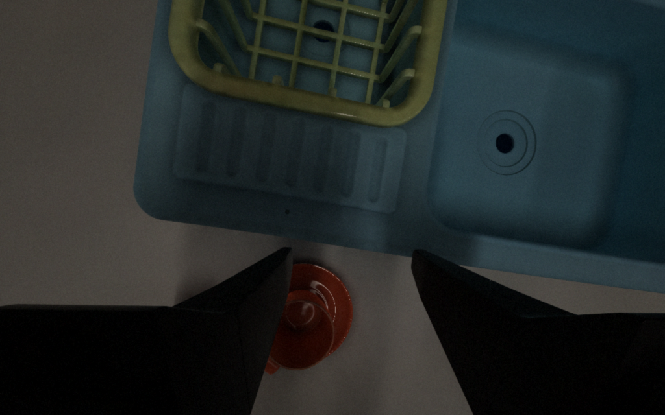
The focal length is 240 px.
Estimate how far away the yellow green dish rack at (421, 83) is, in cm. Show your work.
Physical span ≈ 13.7 cm
Edges: (177, 63), (437, 63)
Span in the image = 437 - 177 = 260 px
Distance = focal length * physical span / span in the image = 240 * 13.7 / 260 = 12.6 cm
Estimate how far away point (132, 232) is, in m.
0.22
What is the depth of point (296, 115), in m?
0.13
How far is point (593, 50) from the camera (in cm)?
20.0
